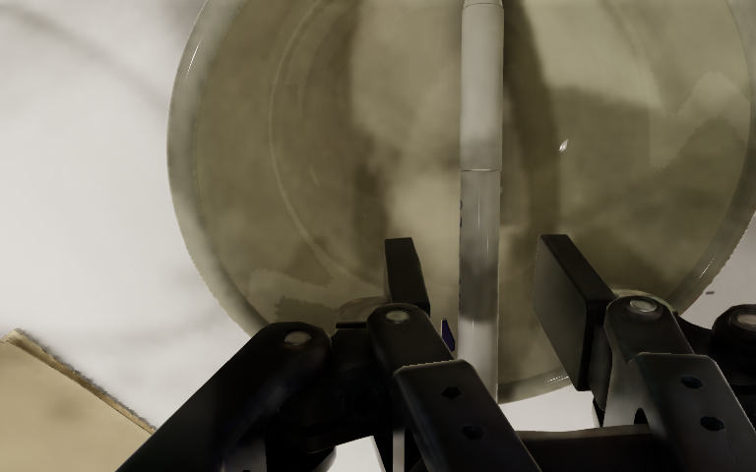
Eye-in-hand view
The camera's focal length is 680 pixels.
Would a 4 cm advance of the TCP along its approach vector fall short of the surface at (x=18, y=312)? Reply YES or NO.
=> YES
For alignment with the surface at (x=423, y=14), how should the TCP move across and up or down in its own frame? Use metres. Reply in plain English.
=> The sideways and vertical offset from the gripper's axis to the surface at (x=423, y=14) is 0.010 m left and 0.059 m up.
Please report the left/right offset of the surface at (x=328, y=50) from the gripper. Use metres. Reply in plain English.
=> The left/right displacement of the surface at (x=328, y=50) relative to the tool tip is 0.036 m left.
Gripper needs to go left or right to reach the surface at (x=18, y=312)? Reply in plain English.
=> Aligning the TCP with the surface at (x=18, y=312) requires a shift to the left.
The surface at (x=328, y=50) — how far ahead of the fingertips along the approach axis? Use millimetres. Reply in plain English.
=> Projected onto the approach axis, the distance from the fingertips to the surface at (x=328, y=50) comes to 34 mm.
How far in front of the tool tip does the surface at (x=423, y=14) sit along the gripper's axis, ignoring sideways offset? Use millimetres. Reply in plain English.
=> The approach-axis offset between the TCP and the surface at (x=423, y=14) is 35 mm.
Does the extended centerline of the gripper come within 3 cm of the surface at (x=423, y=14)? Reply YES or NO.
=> NO
